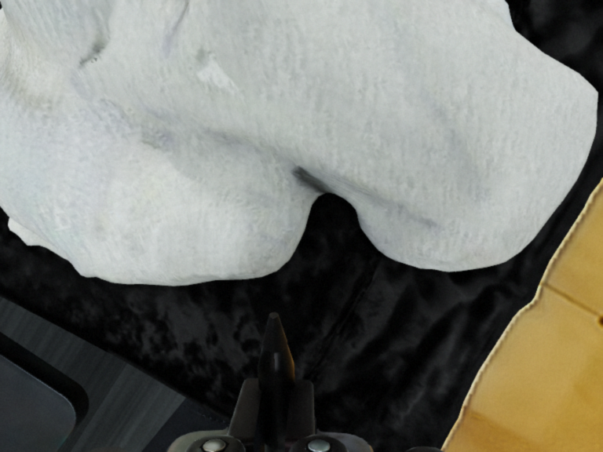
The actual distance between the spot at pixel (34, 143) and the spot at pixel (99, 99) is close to 1.2 inches.
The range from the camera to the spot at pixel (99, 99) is 6.1 inches.
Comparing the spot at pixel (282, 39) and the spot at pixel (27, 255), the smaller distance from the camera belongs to the spot at pixel (282, 39).
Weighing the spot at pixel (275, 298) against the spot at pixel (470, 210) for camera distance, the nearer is the spot at pixel (470, 210).
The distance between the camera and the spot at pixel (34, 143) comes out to 6.0 inches.
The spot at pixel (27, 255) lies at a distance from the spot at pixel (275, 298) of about 5.0 inches.
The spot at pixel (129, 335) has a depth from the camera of 8.4 inches.
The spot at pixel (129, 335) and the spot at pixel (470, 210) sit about 6.9 inches from each other.
